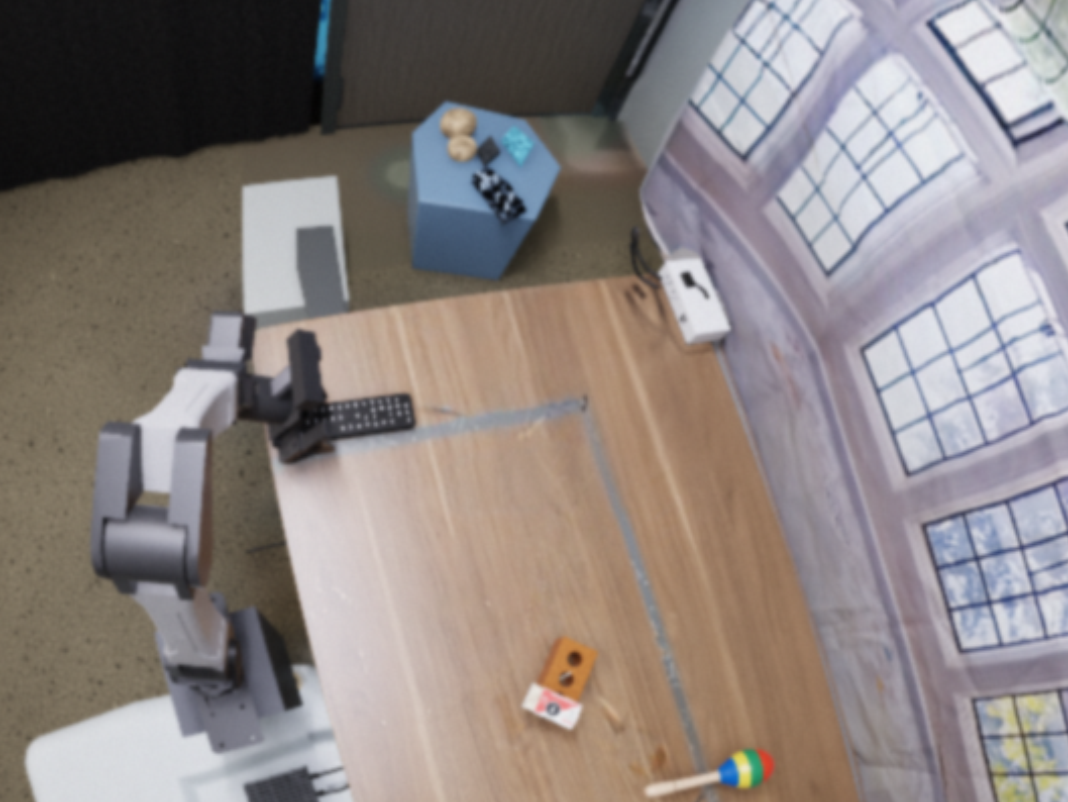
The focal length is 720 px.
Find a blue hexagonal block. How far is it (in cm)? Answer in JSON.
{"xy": [487, 249], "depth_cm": 195.0}
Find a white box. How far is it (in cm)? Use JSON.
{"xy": [687, 275], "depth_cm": 115.2}
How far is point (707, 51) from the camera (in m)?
1.95
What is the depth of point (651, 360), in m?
1.14
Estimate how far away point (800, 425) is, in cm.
102.1
